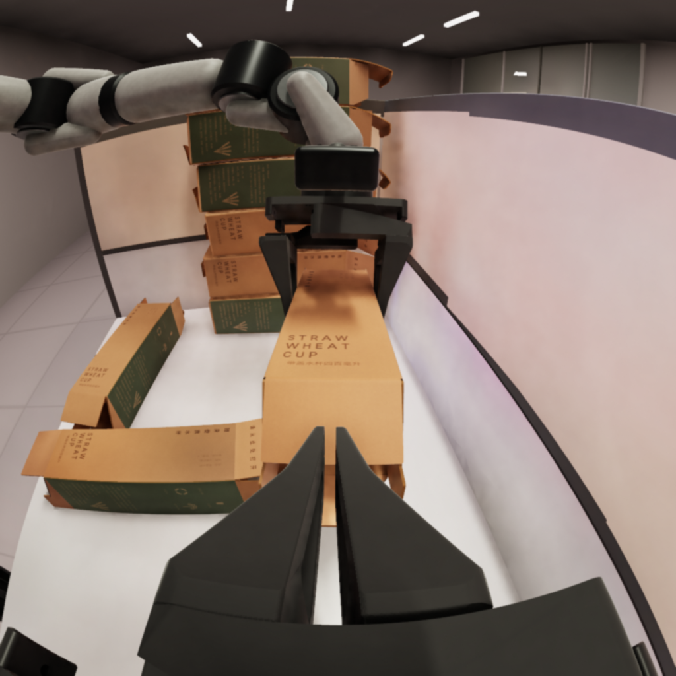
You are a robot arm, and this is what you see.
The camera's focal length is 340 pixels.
Under 60 cm from the camera, the surface at (120, 410)? Answer yes or no.
yes

Depth estimate for the surface at (133, 318), please. No need to be exact.
I'd say 45 cm.

How far back from the lens is the surface at (61, 473)? No need to be exact.
Around 23 cm.

